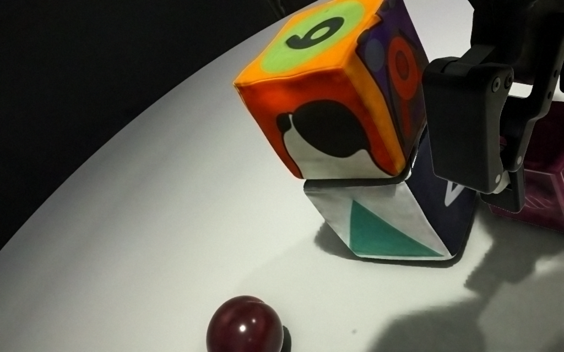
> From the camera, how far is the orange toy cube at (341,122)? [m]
0.242 meters.
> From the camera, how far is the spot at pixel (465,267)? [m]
0.292 meters.
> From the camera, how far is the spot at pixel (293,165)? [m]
0.290 meters.
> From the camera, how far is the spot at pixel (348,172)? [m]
0.269 meters.
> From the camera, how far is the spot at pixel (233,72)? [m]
0.803 meters.
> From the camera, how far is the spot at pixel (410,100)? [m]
0.263 meters.
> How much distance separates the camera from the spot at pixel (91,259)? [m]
0.575 meters.
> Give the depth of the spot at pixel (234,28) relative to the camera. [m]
1.084 meters.
